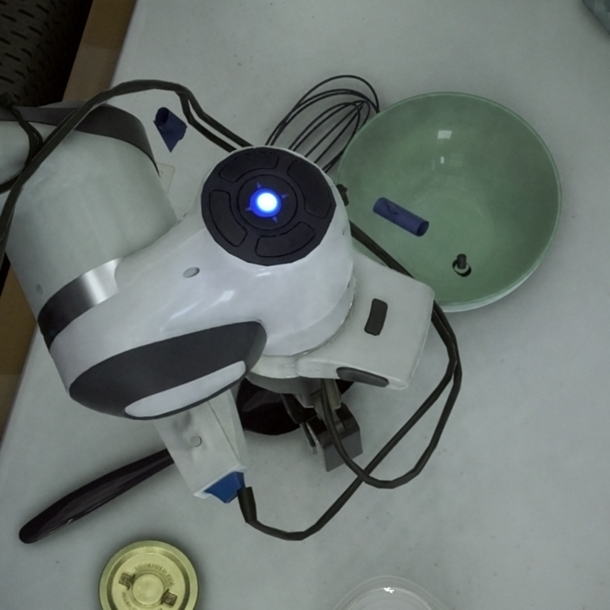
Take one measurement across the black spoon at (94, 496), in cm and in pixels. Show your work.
Real size: about 1.8 cm
Edges: (87, 483), (100, 506)
Size in pixels = sqrt((100 - 87)^2 + (506 - 483)^2) = 26 px
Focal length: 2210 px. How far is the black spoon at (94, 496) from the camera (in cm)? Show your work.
Distance from the camera = focal length * real size / size in pixels = 2210 * 1.8 / 26 = 153.0 cm
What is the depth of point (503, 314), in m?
1.494
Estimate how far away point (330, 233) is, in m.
1.157
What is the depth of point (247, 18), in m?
1.569
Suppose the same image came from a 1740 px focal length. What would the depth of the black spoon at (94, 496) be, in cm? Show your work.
Distance from the camera = focal length * real size / size in pixels = 1740 * 1.8 / 26 = 120.5 cm
